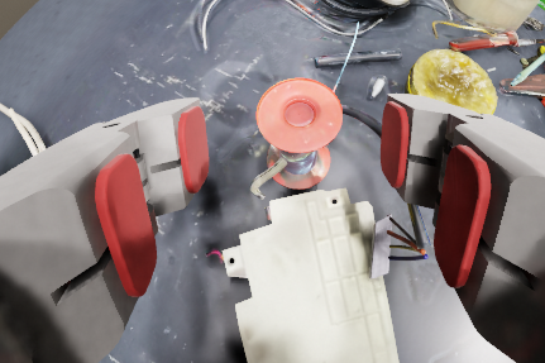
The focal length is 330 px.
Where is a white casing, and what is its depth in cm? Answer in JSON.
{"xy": [338, 309], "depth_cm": 19.0}
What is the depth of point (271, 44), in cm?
24.6
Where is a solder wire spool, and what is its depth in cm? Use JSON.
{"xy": [293, 116], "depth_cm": 16.4}
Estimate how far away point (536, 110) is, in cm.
25.0
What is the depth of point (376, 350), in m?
0.186
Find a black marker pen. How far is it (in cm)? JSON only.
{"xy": [387, 57], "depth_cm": 24.0}
